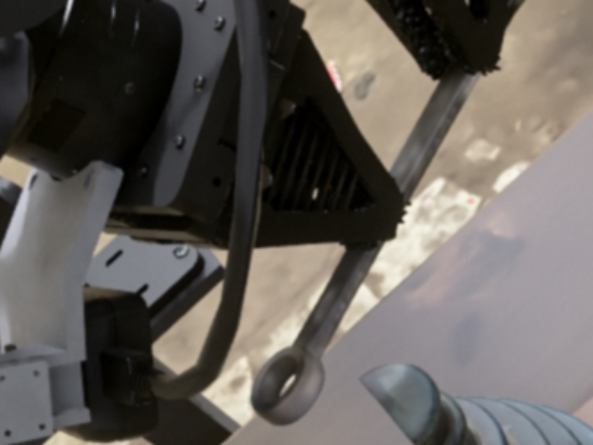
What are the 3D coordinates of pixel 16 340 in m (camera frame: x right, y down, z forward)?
(-0.081, 0.034, 0.324)

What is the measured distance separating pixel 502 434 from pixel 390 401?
2.23 inches

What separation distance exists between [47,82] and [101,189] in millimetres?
31

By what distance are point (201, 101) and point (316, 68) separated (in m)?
0.055

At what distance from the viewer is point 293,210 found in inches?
13.34

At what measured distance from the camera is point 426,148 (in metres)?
0.377

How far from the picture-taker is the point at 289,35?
12.05 inches

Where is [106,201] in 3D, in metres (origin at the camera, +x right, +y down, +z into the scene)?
(-0.050, -0.005, 0.296)

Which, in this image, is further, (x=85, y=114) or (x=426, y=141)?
(x=426, y=141)

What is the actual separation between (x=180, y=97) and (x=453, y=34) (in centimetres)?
11.7

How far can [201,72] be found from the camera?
290mm

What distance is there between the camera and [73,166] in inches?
11.92

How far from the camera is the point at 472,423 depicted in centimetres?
42.9

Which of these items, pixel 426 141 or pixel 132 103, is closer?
pixel 132 103

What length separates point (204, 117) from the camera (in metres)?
0.280

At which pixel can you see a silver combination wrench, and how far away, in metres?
(262, 391), 0.361 metres

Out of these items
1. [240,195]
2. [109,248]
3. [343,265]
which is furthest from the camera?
[109,248]

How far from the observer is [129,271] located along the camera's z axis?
72.4cm
